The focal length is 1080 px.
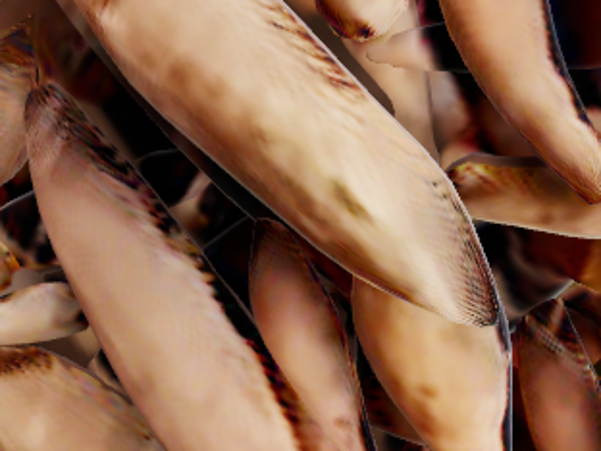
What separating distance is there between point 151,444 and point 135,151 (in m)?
0.064

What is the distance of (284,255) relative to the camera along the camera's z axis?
0.653 ft

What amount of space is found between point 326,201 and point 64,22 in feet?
0.417

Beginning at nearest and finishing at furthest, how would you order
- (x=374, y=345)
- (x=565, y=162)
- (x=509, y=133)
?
(x=565, y=162) < (x=374, y=345) < (x=509, y=133)

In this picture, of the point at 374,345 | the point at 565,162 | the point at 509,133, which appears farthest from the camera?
the point at 509,133

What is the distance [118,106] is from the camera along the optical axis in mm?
250

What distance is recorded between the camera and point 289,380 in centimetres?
20.3

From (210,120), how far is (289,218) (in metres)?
0.019

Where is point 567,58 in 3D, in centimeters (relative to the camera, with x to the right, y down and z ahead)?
(4.5, -2.8, 18.0)

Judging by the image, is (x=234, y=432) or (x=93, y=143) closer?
(x=234, y=432)

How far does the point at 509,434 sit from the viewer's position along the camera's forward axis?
0.195 m

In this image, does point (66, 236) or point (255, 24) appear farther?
point (66, 236)

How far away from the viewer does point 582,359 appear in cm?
20.7

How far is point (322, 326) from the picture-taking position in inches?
7.82

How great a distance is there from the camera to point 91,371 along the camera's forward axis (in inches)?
9.62

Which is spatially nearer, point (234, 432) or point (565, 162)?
point (565, 162)

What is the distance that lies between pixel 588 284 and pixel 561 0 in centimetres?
5.4

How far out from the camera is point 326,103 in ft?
0.531

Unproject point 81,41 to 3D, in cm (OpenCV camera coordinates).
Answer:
(-5.1, -4.3, 25.7)

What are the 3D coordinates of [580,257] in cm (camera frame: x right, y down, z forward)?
(5.2, 0.6, 19.7)

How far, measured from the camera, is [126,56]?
0.569 ft

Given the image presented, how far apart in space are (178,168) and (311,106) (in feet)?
0.253

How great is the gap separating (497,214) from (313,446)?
5.5 centimetres
